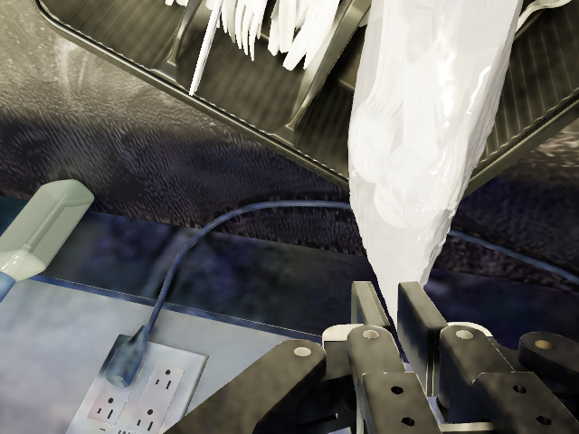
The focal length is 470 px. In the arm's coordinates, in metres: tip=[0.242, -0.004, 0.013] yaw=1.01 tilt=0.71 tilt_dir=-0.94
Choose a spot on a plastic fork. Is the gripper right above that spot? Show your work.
Plastic fork: pixel (257, 9)
Spot straight below the gripper: (416, 127)
Error right in the picture ≈ -0.103 m
Error up in the picture ≈ 0.010 m
Picture right, in the arm's axes = (cos(yaw), sin(yaw)) = (cos(1.01), sin(1.01)) = (0.532, 0.847)
Picture up, in the arm's axes = (-sin(yaw), cos(yaw)) = (-0.847, 0.532)
Move = error right * picture right + error up * picture up = -0.103 * (0.532, 0.847) + 0.010 * (-0.847, 0.532) = (-0.063, -0.082) m
New position = tip + move = (0.242, -0.004) + (-0.063, -0.082) = (0.179, -0.086) m
Length of the move = sqrt((-0.063)^2 + (-0.082)^2) = 0.103 m
Lined up (within 0.02 m)? 0.103 >= 0.02, so no
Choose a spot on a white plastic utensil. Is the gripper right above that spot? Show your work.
White plastic utensil: pixel (217, 4)
Spot straight below the gripper: (416, 127)
Error right in the picture ≈ -0.121 m
Error up in the picture ≈ 0.017 m
Picture right, in the arm's axes = (cos(yaw), sin(yaw)) = (cos(1.01), sin(1.01)) = (0.532, 0.847)
Picture up, in the arm's axes = (-sin(yaw), cos(yaw)) = (-0.847, 0.532)
Move = error right * picture right + error up * picture up = -0.121 * (0.532, 0.847) + 0.017 * (-0.847, 0.532) = (-0.079, -0.093) m
New position = tip + move = (0.242, -0.004) + (-0.079, -0.093) = (0.163, -0.097) m
Length of the move = sqrt((-0.079)^2 + (-0.093)^2) = 0.122 m
Lined up (within 0.02 m)? 0.122 >= 0.02, so no
